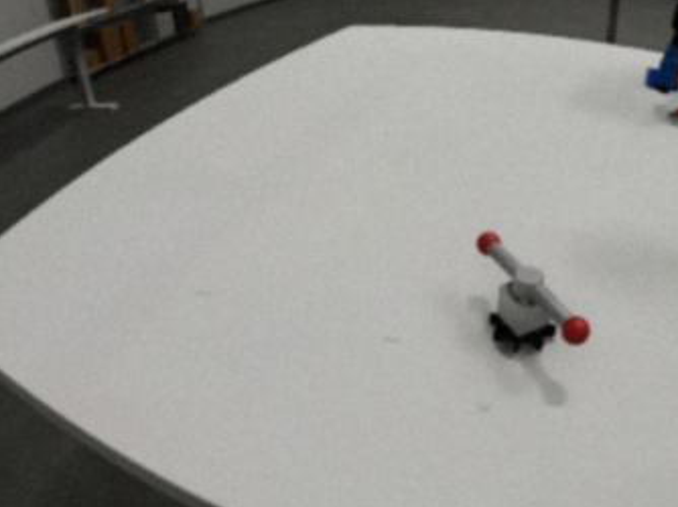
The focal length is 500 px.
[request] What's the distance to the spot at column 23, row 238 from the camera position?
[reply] 340 millimetres
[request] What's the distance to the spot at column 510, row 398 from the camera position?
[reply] 177 millimetres
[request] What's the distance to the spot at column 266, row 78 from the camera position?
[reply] 579 millimetres
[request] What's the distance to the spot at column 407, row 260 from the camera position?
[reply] 256 millimetres
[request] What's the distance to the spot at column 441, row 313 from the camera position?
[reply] 221 millimetres
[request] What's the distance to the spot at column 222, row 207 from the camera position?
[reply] 327 millimetres
